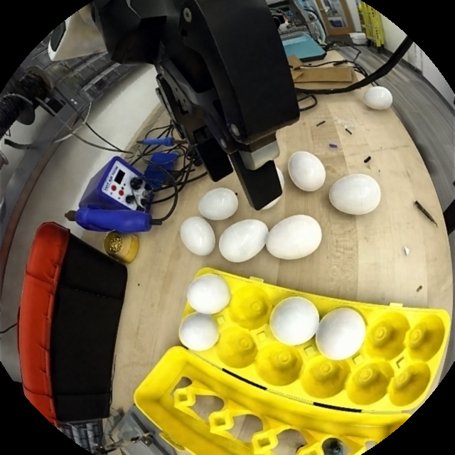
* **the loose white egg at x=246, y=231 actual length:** 61 millimetres.
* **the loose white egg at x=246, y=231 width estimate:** 42 millimetres.
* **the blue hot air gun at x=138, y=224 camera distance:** 277 millimetres.
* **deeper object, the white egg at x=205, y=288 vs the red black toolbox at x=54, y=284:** The red black toolbox.
